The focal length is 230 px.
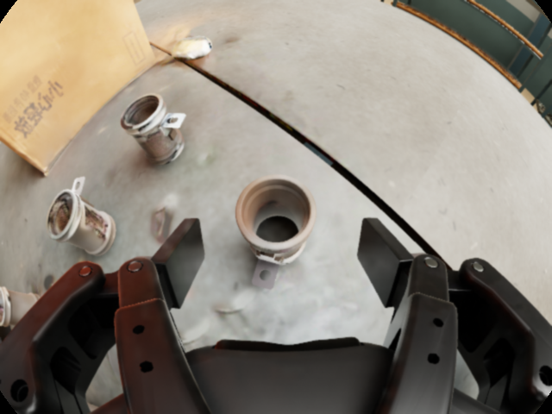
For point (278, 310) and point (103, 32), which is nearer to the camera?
point (278, 310)

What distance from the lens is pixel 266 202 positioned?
0.194 meters

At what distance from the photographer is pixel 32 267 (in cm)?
21.4

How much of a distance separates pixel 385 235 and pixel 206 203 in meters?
0.206

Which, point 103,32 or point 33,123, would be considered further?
point 103,32

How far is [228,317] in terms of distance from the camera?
20.2 cm

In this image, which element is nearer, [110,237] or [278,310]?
[278,310]

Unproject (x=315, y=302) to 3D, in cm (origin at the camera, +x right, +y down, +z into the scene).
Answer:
(3.8, 9.2, 20.6)

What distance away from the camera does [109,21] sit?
0.228 m

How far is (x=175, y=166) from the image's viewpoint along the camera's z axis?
269mm

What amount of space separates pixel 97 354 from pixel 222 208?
20.5 cm

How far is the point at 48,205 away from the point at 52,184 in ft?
0.142

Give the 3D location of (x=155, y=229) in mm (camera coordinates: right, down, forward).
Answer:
(-139, 26, 238)

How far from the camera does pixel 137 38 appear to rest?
0.302 m

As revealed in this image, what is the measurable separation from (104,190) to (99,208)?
0.091ft

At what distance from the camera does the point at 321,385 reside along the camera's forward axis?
3.0 centimetres

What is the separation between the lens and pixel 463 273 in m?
0.053
